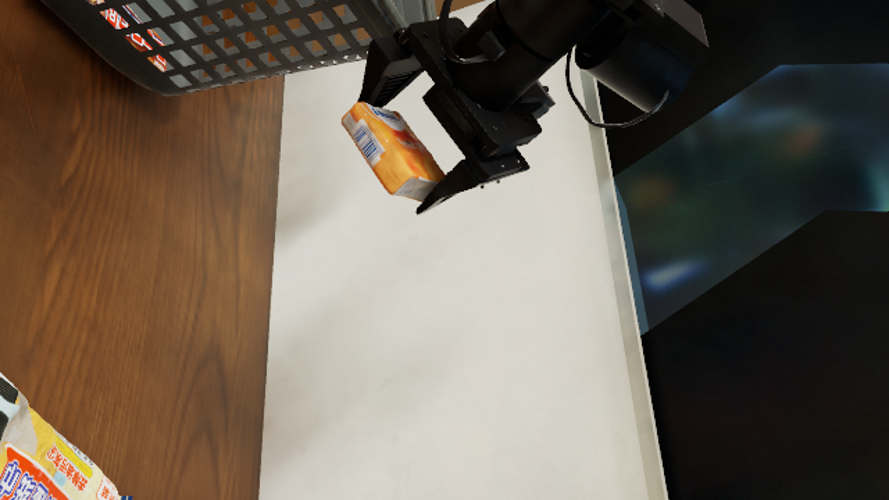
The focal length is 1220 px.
Give me the depth of the orange tissue pack.
approx. 82.6 centimetres
Give an estimate of the overall length of the orange tissue pack.
approx. 8.0 centimetres
